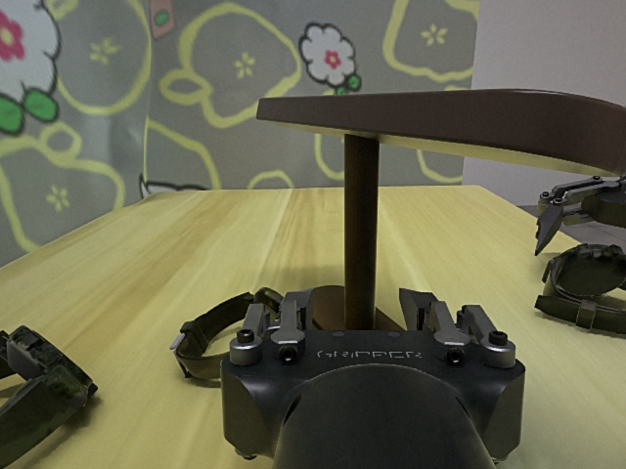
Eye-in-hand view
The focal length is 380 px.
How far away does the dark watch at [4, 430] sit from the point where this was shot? 16.3 cm.
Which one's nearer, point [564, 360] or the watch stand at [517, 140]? The watch stand at [517, 140].
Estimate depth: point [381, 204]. 57.1 cm.
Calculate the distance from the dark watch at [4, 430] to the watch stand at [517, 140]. 21.9 cm.
